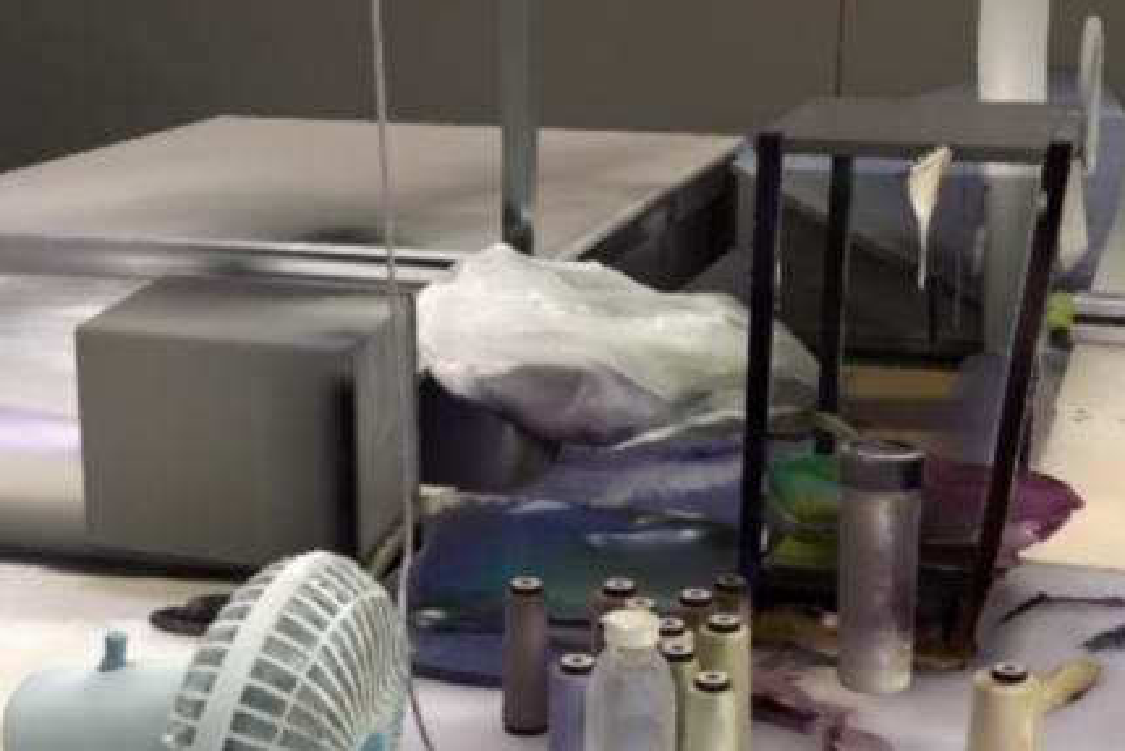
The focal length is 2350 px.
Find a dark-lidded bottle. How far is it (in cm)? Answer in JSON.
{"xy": [888, 590], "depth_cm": 200.4}
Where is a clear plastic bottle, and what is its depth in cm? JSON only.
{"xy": [647, 697], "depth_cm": 164.8}
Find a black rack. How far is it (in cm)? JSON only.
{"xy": [851, 312], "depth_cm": 204.1}
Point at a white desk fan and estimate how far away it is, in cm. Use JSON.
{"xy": [294, 689], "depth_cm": 128.2}
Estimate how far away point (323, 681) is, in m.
1.309
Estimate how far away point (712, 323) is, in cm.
302.8
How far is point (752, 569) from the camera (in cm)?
212.2
